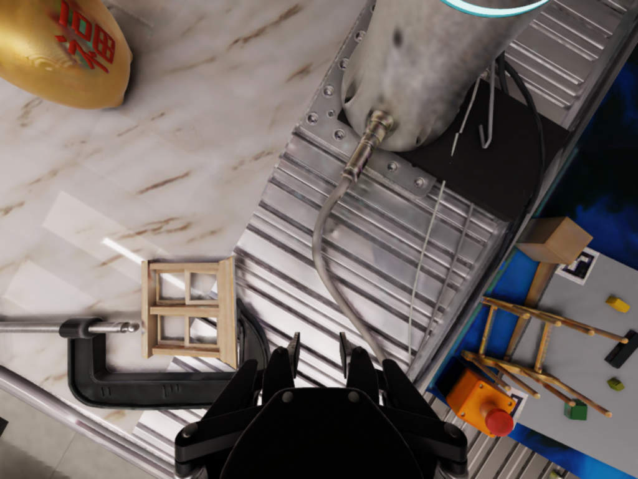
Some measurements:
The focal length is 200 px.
> As seen in the photo, which lies farther from the camera: the point at (110, 23) or the orange emergency stop button at (492, 420)?
orange emergency stop button at (492, 420)
> Which has the lower depth value, the wooden rack at (549, 319) or the point at (353, 456)?
point at (353, 456)
> Depth-wise, which is further back, the point at (417, 226) or the point at (565, 410)?
point at (565, 410)
> So how far away from us is the light brown block at (561, 234) in this picture? Give it in cm. Leave out the unit.
33.9
